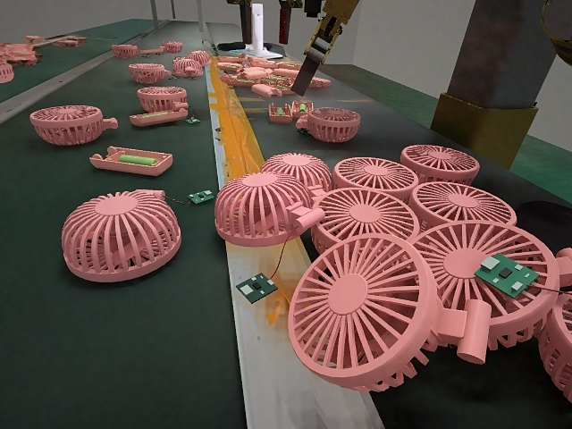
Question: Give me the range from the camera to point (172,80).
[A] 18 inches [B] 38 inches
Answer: [B] 38 inches

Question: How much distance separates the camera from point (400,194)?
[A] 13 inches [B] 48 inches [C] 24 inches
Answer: [A] 13 inches

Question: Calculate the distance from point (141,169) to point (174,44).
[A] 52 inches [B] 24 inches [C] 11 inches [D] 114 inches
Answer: [A] 52 inches

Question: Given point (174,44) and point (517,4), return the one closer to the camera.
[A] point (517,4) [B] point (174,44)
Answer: [A] point (517,4)

